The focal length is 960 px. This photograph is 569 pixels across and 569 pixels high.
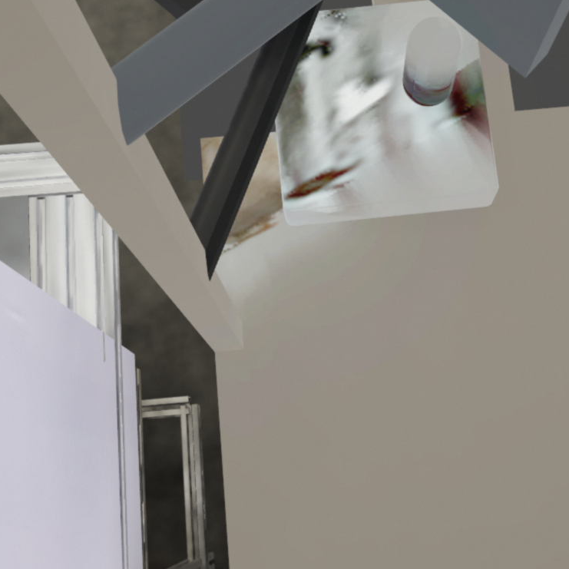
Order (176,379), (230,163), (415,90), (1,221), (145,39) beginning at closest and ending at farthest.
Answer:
(230,163), (415,90), (1,221), (176,379), (145,39)

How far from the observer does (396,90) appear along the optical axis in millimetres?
985

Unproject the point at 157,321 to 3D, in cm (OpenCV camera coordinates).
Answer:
(-23.3, 6.7, 177.7)

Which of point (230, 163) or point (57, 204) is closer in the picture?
point (230, 163)

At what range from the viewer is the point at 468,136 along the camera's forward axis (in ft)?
3.180

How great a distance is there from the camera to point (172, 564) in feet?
5.532

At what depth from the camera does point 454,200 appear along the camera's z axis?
38.38 inches

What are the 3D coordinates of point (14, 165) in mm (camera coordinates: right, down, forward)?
(-290, -128, 1047)

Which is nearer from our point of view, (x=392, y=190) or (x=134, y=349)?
(x=392, y=190)

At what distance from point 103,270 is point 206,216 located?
0.345 metres

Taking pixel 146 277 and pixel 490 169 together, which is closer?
pixel 490 169

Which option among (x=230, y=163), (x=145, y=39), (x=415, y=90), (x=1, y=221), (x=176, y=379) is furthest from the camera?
(x=145, y=39)

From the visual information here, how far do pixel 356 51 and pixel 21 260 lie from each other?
1.360 feet

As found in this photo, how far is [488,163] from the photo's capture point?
96.2 centimetres

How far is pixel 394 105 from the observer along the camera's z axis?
0.982m

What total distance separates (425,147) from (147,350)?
0.924m

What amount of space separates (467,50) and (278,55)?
325 millimetres

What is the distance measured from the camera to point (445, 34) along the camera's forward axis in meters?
0.876

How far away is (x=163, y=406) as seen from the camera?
1596 mm

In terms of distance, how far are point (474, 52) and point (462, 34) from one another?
0.079ft

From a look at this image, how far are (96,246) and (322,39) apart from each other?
325 millimetres

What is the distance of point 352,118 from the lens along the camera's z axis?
3.221ft

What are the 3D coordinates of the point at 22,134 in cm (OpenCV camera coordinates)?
(-50.0, -28.7, 186.5)
